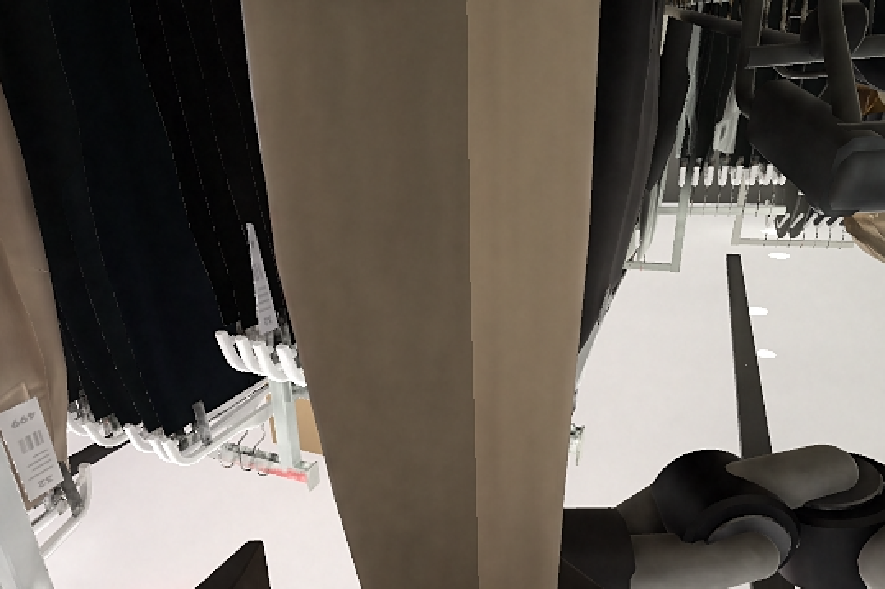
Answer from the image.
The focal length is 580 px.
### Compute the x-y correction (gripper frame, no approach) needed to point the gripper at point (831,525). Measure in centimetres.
23.0 centimetres right and 11.0 centimetres down

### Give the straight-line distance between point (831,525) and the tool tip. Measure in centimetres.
29.4 centimetres

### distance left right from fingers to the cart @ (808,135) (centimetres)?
17.3 centimetres right

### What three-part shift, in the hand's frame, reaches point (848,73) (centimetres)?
19.0 centimetres right, 9.6 centimetres up and 16.8 centimetres forward

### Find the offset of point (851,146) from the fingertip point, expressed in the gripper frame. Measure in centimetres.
17.2 centimetres right, 6.9 centimetres up and 13.2 centimetres forward

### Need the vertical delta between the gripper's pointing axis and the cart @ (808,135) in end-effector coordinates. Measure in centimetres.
7.2 centimetres up

